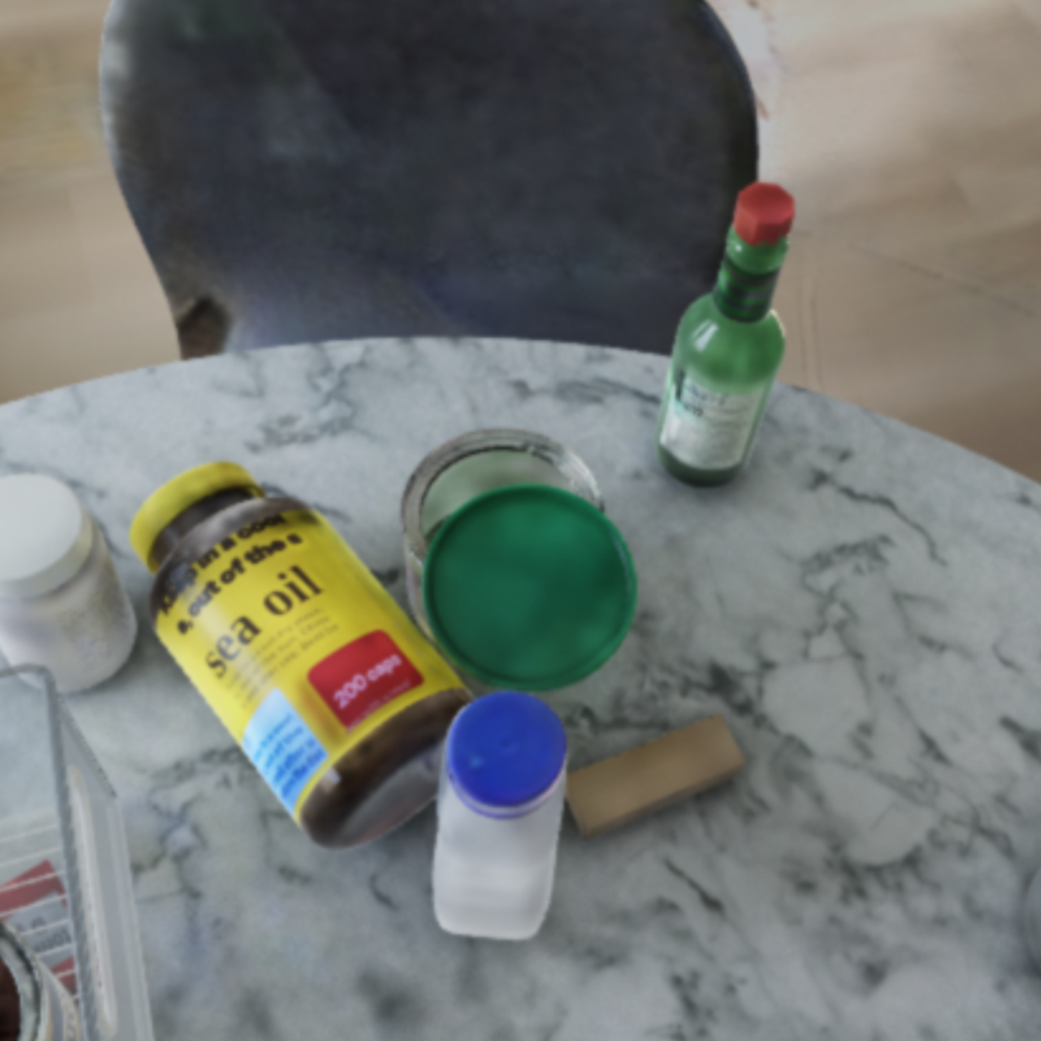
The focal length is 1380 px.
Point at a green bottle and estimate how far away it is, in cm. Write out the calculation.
Location: (719, 349)
Endpoints: (674, 345), (779, 371)
Apparent size = √((779 − 674)² + (371 − 345)²) = 108 px
Real size ≈ 4.8 cm
Distance = focal length × real size / apparent size = 1380 × 4.8 / 108 = 61.3 cm
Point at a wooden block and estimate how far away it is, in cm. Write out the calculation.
Location: (661, 765)
Endpoints: (571, 810), (733, 741)
Apparent size = √((733 − 571)² + (810 − 741)²) = 176 px
Real size ≈ 7.5 cm
Distance = focal length × real size / apparent size = 1380 × 7.5 / 176 = 58.8 cm
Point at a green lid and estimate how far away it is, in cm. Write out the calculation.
Location: (488, 608)
Endpoints: (422, 589), (636, 589)
Apparent size = 636 − 422 = 214 px
Real size ≈ 8.6 cm
Distance = focal length × real size / apparent size = 1380 × 8.6 / 214 = 55.5 cm
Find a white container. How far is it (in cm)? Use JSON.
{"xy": [105, 630], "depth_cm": 55.6}
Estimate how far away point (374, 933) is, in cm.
54.3
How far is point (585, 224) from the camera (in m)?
0.95
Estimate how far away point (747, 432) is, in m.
0.65
